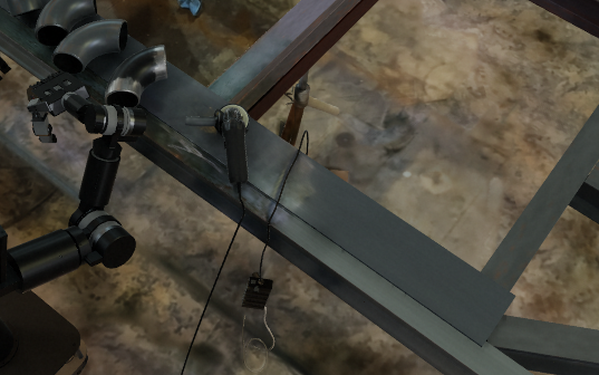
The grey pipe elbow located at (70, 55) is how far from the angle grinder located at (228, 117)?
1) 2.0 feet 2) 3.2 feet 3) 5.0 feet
1
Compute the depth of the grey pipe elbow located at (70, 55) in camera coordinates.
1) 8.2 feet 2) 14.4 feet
1
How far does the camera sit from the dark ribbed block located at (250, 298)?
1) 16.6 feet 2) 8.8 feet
2
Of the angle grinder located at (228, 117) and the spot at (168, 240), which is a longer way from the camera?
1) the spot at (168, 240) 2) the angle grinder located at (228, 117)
1
